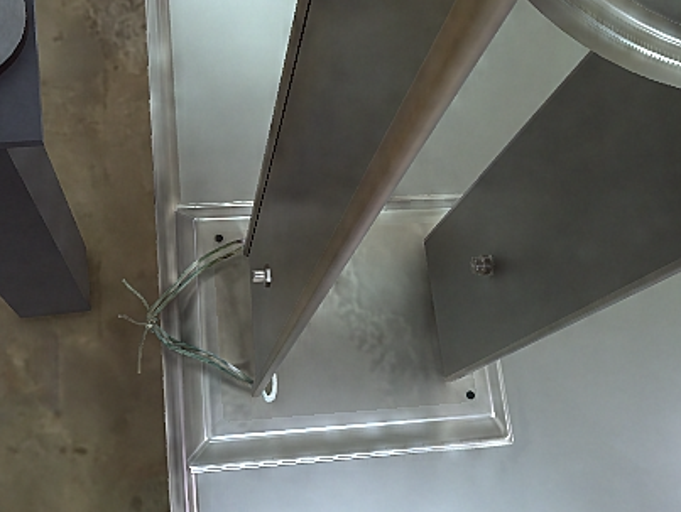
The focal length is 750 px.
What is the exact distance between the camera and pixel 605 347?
2.358ft

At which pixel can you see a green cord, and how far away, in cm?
[247, 382], 60.8 cm

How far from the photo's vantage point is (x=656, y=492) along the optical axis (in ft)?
2.237

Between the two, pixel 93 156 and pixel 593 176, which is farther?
pixel 93 156

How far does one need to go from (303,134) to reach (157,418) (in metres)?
1.130

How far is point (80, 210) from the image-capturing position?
1483 mm

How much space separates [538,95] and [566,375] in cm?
29.4

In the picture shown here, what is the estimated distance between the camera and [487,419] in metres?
0.649

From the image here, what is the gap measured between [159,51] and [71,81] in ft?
3.115

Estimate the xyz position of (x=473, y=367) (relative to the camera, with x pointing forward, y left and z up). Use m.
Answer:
(0.588, -0.104, -0.088)

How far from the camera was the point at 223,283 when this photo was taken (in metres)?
0.641

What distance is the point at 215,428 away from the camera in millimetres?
601

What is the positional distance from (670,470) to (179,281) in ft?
1.562

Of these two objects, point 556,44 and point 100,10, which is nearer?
point 556,44

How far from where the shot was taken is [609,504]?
0.670 m

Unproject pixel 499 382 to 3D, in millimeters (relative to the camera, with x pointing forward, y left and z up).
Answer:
(684, -144, -116)

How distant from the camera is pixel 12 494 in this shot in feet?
4.232
